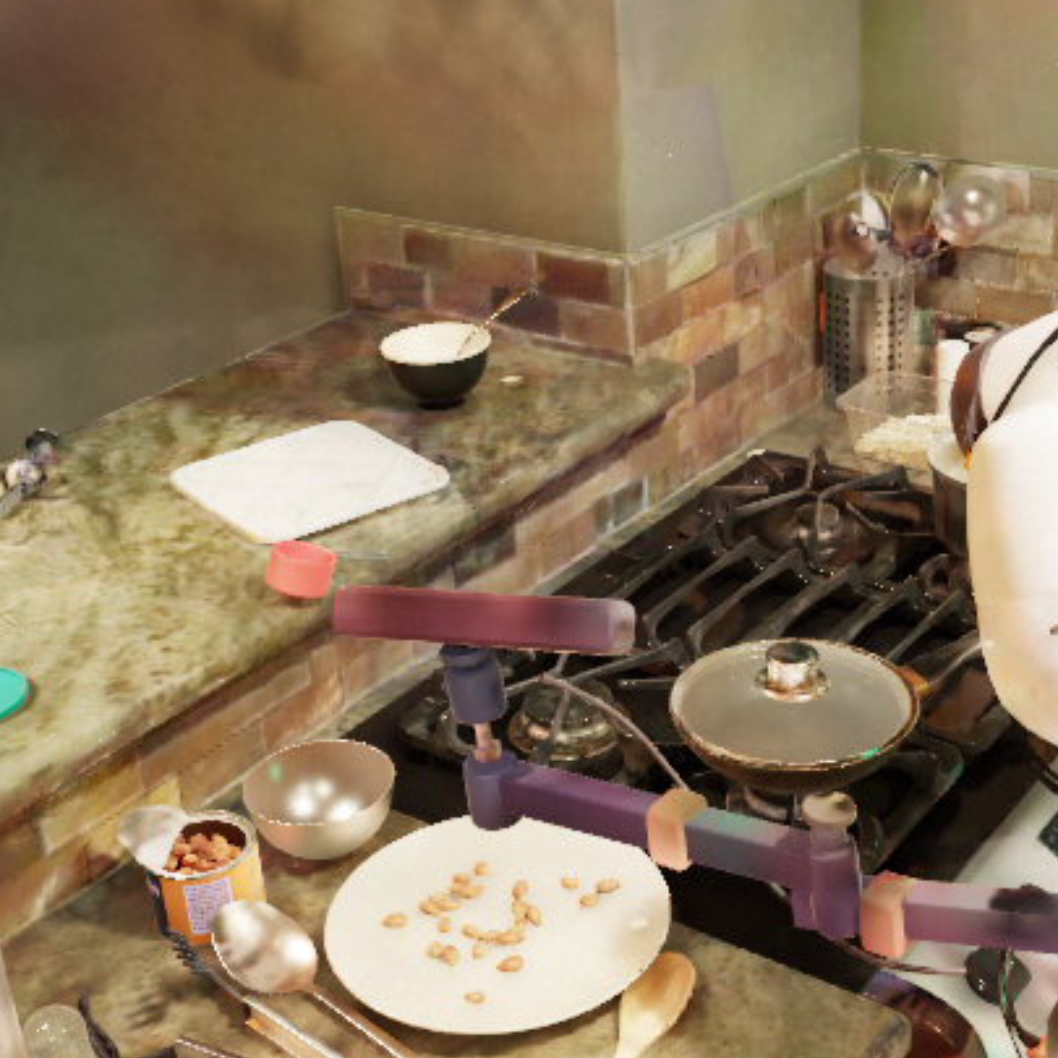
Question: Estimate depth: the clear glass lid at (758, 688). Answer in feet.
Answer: 4.7 feet

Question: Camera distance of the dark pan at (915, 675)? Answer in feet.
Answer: 4.9 feet

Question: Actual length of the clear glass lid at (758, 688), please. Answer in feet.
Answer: 0.6 feet

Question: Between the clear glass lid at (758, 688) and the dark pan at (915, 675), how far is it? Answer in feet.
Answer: 0.5 feet

